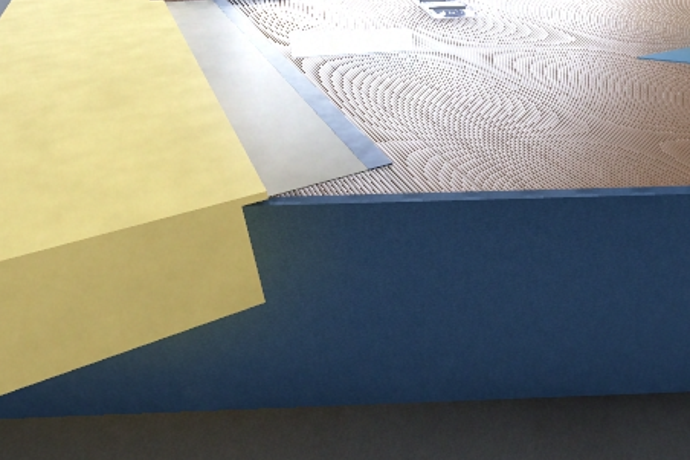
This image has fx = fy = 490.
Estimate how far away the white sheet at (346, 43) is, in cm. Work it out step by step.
Actual size ≈ 33.8 cm
Endpoints: (291, 45), (411, 41)
Apparent size = √((411 - 291)² + (45 - 41)²) = 120 px
Distance from the camera = focal length · actual size / apparent size = 490 · 33.8 / 120 = 138.0 cm
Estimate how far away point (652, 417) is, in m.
0.977
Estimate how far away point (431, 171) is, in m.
0.796
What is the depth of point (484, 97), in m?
1.058
